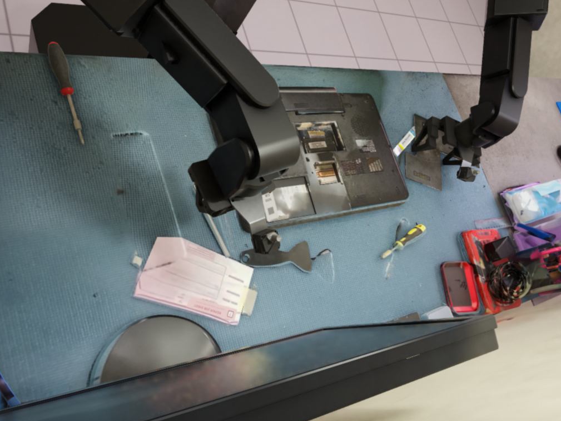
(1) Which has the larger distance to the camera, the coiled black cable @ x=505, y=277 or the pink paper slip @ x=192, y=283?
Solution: The coiled black cable.
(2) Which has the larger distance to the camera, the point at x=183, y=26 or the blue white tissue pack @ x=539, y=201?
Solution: The blue white tissue pack @ x=539, y=201.
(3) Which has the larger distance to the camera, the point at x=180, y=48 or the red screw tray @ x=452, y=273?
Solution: The red screw tray @ x=452, y=273.
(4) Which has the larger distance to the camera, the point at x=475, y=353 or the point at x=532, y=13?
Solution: The point at x=532, y=13.
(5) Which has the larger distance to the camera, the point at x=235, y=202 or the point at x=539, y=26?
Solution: The point at x=539, y=26.
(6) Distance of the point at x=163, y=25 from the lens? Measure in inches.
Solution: 18.8 in.
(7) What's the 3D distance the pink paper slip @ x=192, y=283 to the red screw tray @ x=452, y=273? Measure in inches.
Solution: 22.1 in.
